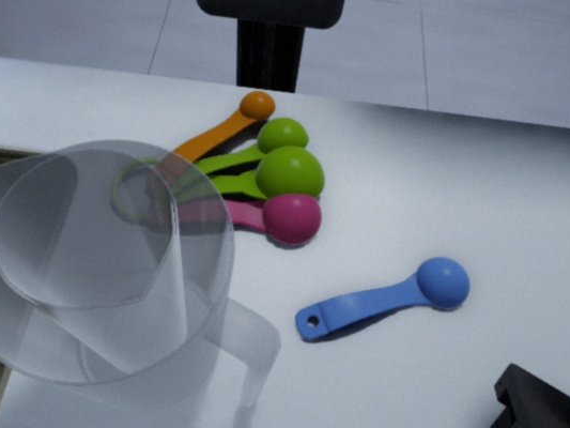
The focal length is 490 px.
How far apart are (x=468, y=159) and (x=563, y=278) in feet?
0.326

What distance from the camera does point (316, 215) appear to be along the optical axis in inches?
12.13

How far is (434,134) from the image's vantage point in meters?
0.368

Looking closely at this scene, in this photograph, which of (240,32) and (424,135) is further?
(240,32)

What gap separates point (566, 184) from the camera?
35.6 cm

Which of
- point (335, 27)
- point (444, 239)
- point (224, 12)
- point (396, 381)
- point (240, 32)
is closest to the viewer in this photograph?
point (396, 381)

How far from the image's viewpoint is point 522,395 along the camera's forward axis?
0.203 meters

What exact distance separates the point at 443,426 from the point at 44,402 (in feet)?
0.695

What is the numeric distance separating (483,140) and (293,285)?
184mm

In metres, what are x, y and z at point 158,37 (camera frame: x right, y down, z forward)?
(-0.376, -0.524, 1.461)

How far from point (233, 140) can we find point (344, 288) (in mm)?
129

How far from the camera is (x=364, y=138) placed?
0.360 m

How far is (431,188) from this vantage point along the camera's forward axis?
0.344m

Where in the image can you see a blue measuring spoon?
(434, 290)

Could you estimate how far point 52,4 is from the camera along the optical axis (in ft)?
4.882

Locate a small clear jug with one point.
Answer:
(65, 239)

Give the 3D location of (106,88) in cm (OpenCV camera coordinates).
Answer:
(-13.2, -9.3, 36.0)

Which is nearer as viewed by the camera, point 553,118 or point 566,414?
point 566,414

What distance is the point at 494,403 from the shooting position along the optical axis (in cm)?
27.8
